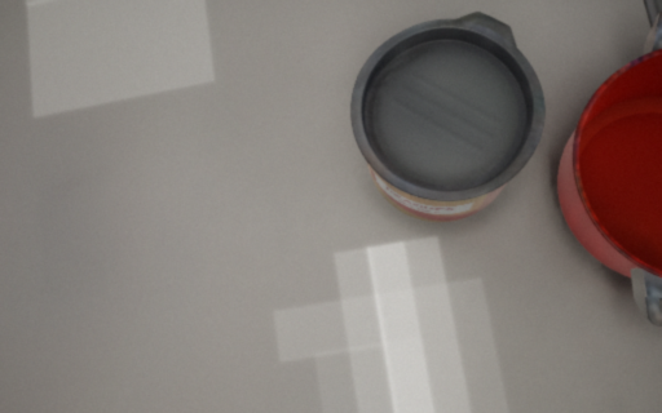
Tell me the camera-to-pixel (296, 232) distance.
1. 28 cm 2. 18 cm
1
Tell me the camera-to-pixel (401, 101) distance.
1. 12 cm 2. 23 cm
2
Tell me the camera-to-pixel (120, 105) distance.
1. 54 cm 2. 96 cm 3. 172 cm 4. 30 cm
4
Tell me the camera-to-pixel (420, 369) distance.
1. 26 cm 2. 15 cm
1
